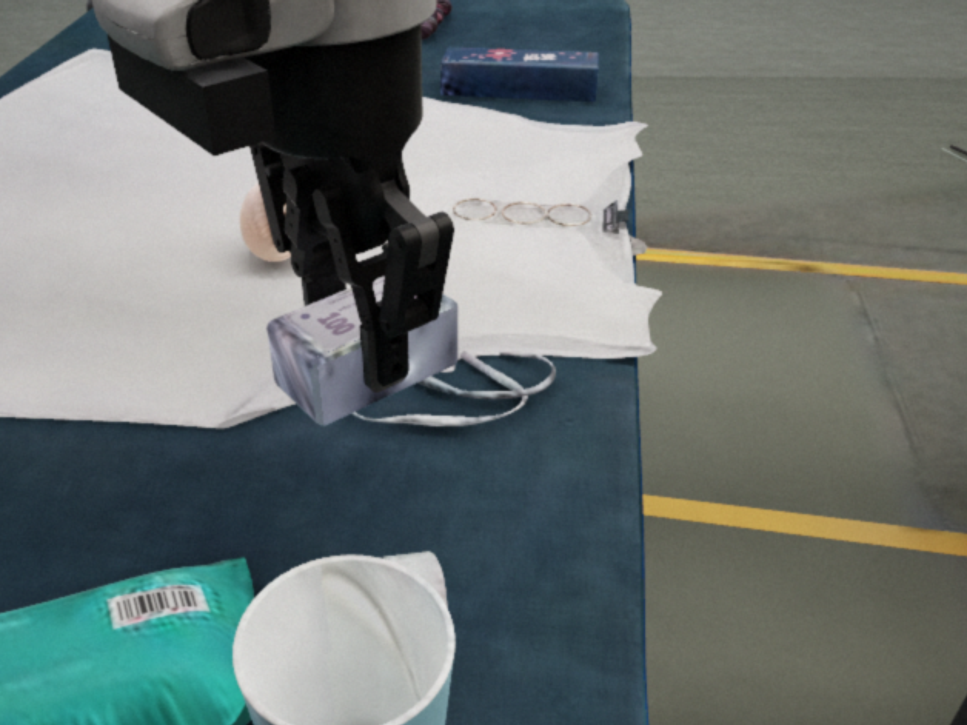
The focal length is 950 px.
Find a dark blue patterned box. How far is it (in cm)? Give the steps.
Location: (544, 74)
Endpoints: (440, 71), (597, 77)
Apparent size = √((597 − 440)² + (77 − 71)²) = 157 px
Physical size ≈ 15.7 cm
Distance from the camera = focal length × physical size ÷ apparent size = 950 × 15.7 ÷ 157 = 95.0 cm
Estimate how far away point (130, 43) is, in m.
0.338
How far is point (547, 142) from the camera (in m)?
0.887
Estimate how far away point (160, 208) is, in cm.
80.7
